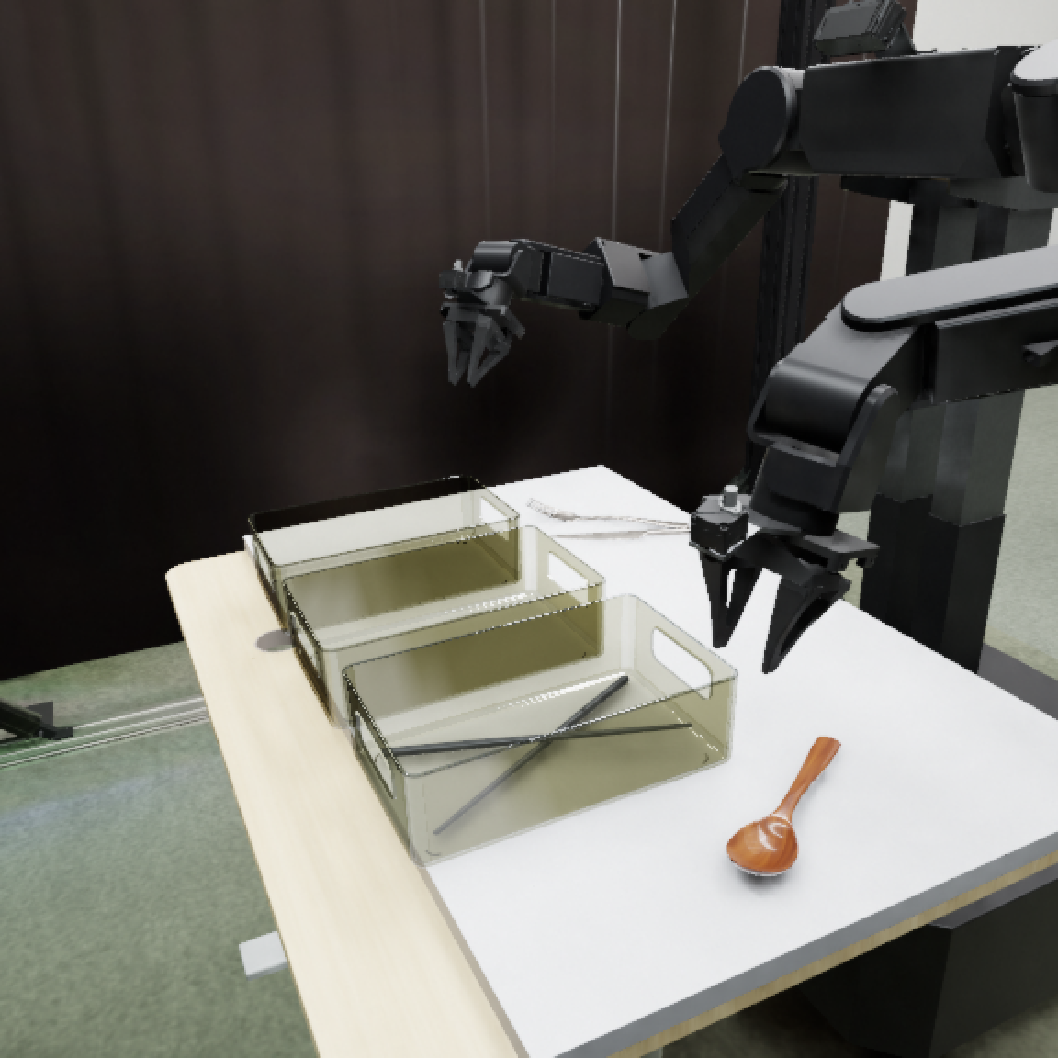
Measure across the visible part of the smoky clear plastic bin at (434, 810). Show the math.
Real span ≈ 28.0 cm
Edge pixels: (363, 772), (738, 672)
Apparent span = √((738 - 363)² + (772 - 672)²) = 388 px
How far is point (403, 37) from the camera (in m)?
1.980
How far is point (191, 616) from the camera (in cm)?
101.2
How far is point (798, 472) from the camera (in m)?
0.583
